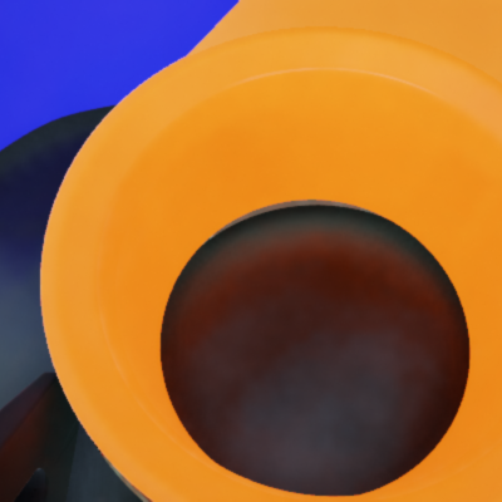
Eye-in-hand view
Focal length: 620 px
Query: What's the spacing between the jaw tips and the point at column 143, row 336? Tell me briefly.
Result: The point at column 143, row 336 is 35 millimetres away.
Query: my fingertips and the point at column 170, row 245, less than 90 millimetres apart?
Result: Yes
